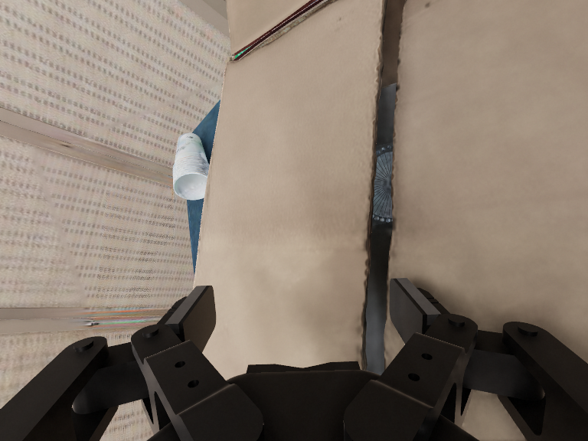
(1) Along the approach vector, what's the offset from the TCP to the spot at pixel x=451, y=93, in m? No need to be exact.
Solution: 0.02 m.
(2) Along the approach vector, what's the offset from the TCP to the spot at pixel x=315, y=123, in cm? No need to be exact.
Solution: 6 cm.
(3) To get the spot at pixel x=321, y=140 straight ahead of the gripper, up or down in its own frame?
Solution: Up.
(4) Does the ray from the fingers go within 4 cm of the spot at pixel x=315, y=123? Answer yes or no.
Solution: No.
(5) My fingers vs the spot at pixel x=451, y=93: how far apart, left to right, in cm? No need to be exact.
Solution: Right by 8 cm.
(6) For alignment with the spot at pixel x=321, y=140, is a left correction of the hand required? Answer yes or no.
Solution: No.
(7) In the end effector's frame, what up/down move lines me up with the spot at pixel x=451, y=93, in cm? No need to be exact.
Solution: Up by 10 cm.
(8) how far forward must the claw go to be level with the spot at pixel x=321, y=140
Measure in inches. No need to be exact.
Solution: 2 in.
